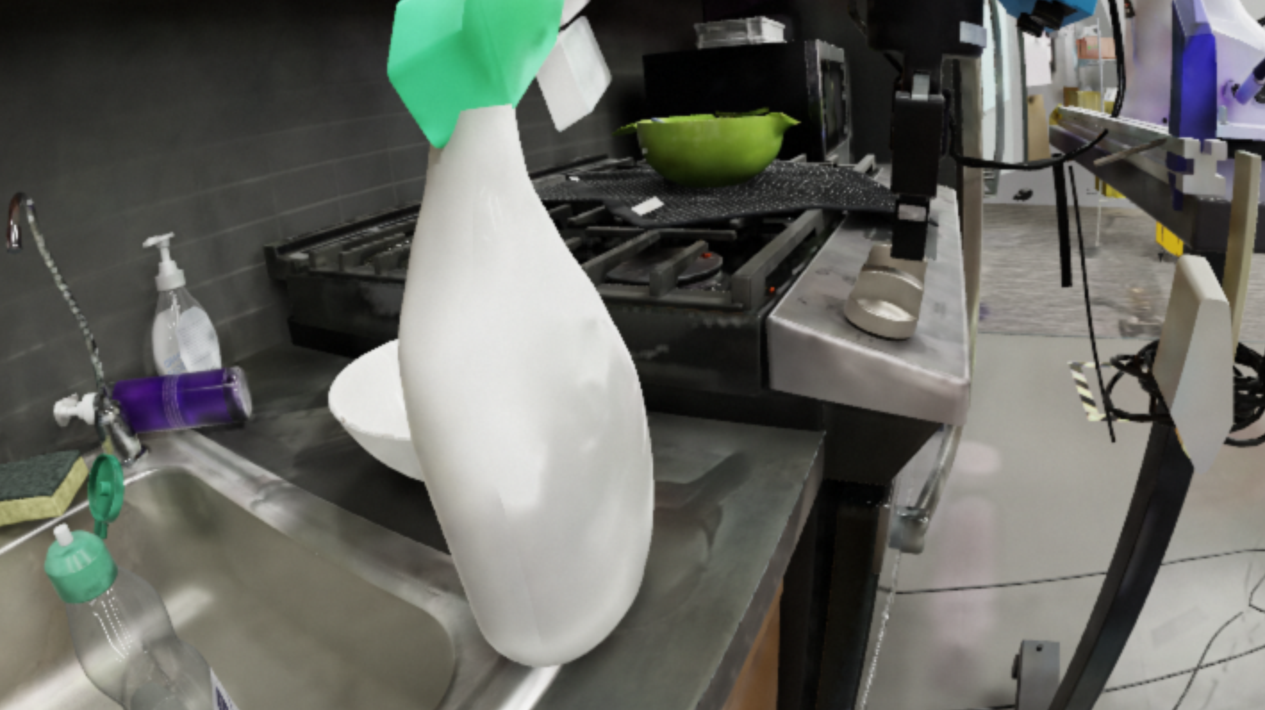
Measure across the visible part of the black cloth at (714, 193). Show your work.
Physical size ≈ 37.9 cm
Opposite edges: (570, 203), (879, 182)
Size in the image = √((879 − 570)² + (203 − 182)²) = 310 px
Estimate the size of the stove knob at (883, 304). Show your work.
Physical size ≈ 4.6 cm
Opposite edges: (873, 336), (896, 269)
Size in the image = √((896 − 873)² + (336 − 269)²) = 71 px
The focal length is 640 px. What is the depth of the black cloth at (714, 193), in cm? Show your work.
Depth = focal length × physical size ÷ size in the image = 640 × 37.9 ÷ 310 = 78.2 cm
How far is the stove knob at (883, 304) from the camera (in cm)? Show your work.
Depth = focal length × physical size ÷ size in the image = 640 × 4.6 ÷ 71 = 41.5 cm
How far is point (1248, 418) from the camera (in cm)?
33.1
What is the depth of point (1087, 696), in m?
0.578
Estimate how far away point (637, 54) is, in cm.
144.9
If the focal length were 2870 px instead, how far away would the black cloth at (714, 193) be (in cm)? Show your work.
Depth = focal length × physical size ÷ size in the image = 2870 × 37.9 ÷ 310 = 350.9 cm
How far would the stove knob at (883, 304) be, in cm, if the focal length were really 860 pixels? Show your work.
Depth = focal length × physical size ÷ size in the image = 860 × 4.6 ÷ 71 = 55.7 cm
